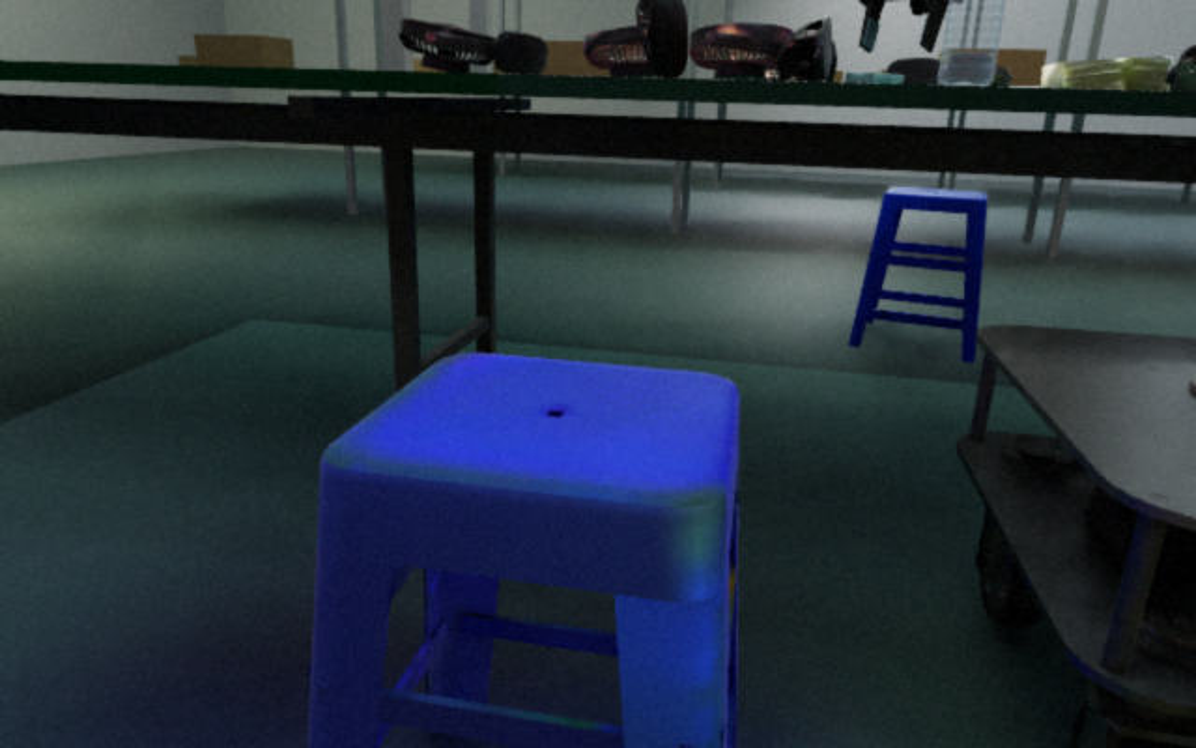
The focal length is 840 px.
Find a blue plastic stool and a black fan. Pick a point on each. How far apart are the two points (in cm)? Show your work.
Blue plastic stool: at (449, 453), depth ≈ 59.1 cm
Black fan: at (449, 40), depth ≈ 120.9 cm
Gap in the image plane ≈ 54.8 cm
Depth gap = 120.9 - 59.1 = 61.8 cm
Distance = √(gap in the image plane² + depth gap²) = √(54.8² + 61.8²) = 82.6 cm
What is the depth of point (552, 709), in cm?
101.4
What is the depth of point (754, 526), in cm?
146.4
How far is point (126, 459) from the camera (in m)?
1.65
